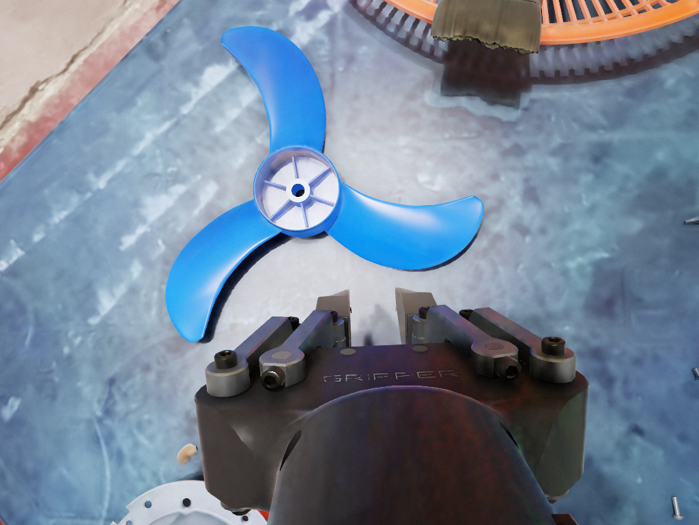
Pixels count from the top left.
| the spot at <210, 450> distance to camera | 11.5 cm. |
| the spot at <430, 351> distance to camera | 13.7 cm. |
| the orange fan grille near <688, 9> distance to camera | 24.4 cm. |
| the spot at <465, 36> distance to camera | 24.1 cm. |
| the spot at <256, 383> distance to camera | 12.3 cm. |
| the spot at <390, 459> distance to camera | 7.0 cm. |
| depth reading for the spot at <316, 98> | 30.5 cm. |
